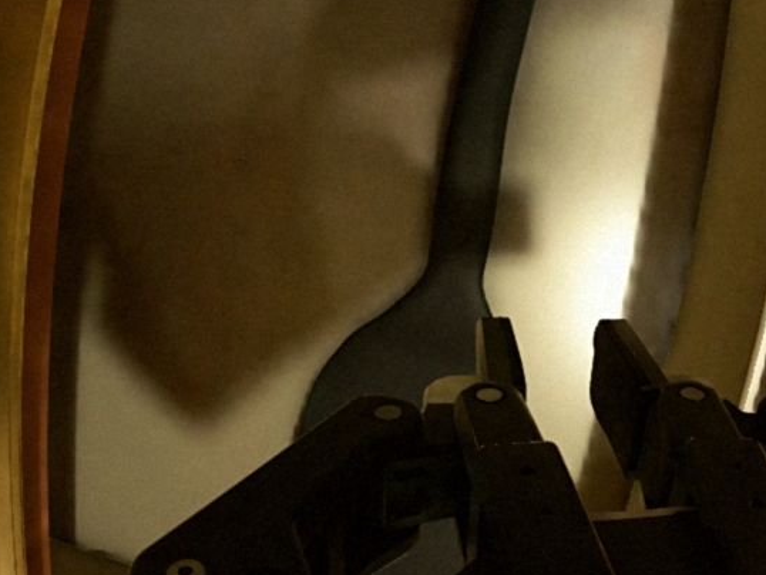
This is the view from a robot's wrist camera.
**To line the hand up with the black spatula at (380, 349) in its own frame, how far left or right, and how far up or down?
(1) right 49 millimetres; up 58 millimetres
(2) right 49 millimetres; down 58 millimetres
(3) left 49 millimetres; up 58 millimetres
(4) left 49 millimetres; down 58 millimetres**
(4)

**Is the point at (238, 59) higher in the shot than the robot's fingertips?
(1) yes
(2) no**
(1)

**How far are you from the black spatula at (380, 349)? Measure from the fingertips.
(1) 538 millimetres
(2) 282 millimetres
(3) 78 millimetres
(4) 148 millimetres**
(4)

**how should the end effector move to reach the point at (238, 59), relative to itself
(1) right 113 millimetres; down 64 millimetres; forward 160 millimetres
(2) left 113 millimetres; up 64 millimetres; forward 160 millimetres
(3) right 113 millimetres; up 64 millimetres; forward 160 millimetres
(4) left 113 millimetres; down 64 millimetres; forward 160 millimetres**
(2)

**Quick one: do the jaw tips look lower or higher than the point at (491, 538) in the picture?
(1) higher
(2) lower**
(1)

